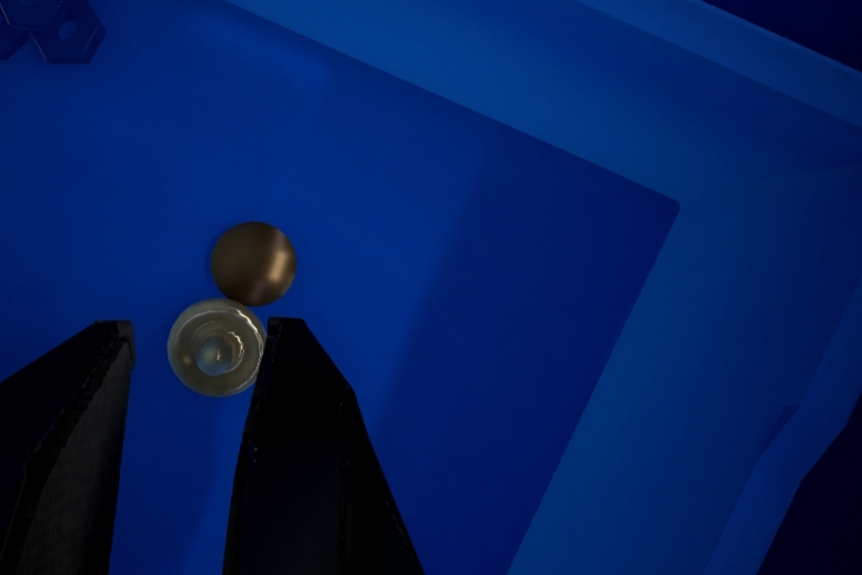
| tool tip to the spot at (341, 279) along axis (cm) | 2 |
| sideways move to the spot at (634, 136) (cm; positive means right) | 4 |
